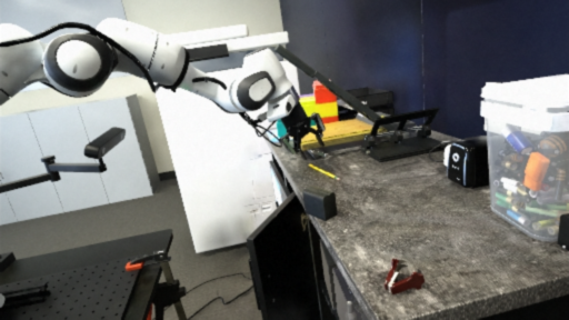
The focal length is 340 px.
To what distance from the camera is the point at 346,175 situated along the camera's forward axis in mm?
995

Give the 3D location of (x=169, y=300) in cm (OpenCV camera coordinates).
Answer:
(-28.1, 34.4, 82.2)

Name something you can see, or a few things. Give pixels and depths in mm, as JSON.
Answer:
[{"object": "dark red staple remover", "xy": [396, 265], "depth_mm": 527}, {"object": "black hole punch", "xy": [383, 151], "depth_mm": 1093}, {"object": "black block", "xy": [317, 199], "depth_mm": 742}]

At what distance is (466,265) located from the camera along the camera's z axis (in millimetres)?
540

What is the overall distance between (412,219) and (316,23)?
86.31 inches

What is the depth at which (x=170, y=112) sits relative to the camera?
198.2 centimetres

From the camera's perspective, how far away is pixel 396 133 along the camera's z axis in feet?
3.706

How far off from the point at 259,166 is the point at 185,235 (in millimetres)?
939

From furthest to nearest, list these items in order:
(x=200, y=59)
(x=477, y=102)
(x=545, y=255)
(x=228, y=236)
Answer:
(x=228, y=236)
(x=200, y=59)
(x=477, y=102)
(x=545, y=255)

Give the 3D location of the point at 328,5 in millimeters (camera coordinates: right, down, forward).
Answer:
(290, -1023, 2215)

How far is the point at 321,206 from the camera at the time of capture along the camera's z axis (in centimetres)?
73.6

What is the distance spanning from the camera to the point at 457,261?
55.1 cm

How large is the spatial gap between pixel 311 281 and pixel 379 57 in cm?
111.6

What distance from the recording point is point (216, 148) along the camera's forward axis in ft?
6.843

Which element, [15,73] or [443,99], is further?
[443,99]

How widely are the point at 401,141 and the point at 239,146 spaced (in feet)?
3.829

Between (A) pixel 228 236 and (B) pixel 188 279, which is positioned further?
(A) pixel 228 236

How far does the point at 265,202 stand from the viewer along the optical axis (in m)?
2.239
